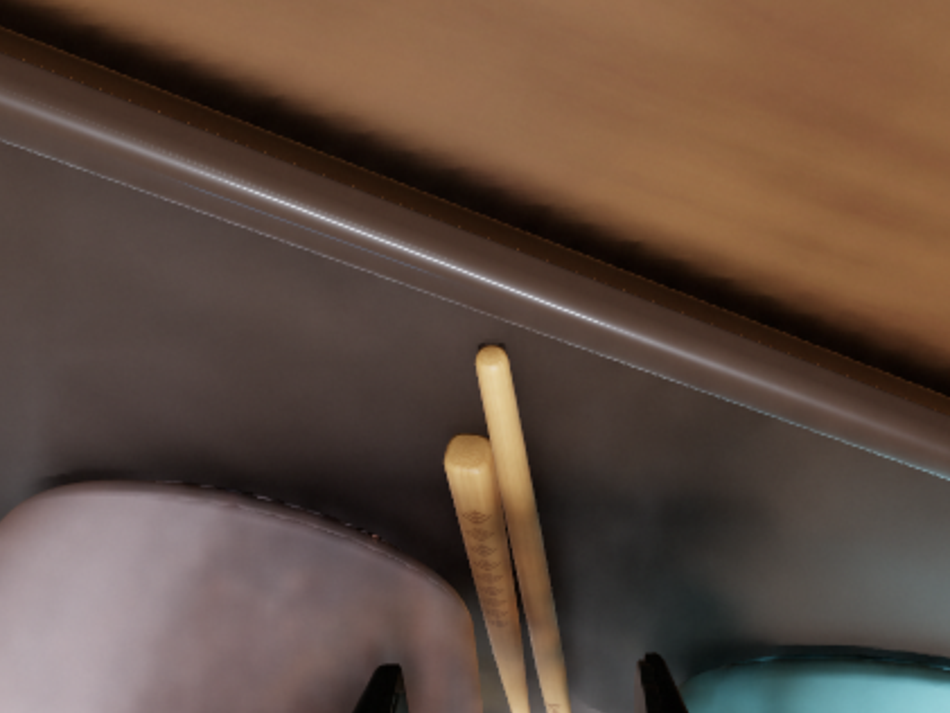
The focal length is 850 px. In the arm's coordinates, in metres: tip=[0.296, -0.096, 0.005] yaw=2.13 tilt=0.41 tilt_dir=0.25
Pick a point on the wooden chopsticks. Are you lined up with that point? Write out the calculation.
Wooden chopsticks: pixel (484, 511)
Where the gripper would land: (556, 482)
Gap right in the image: about -0.010 m
Gap up in the image: about 0.001 m
Image right, in the arm's axes = (cos(yaw), sin(yaw)) = (cos(2.13), sin(2.13)) = (-0.531, 0.848)
Image up, in the arm's axes = (-sin(yaw), cos(yaw)) = (-0.848, -0.531)
Move = gap right * image right + gap up * image up = -0.010 * (-0.531, 0.848) + 0.001 * (-0.848, -0.531) = (0.004, -0.009) m
Target = tip + move = (0.296, -0.096) + (0.004, -0.009) = (0.300, -0.105) m
Distance to move = sqrt(0.004^2 + (-0.009)^2) = 0.010 m
Lined up (within 0.02 m)? 0.010 < 0.02, so yes
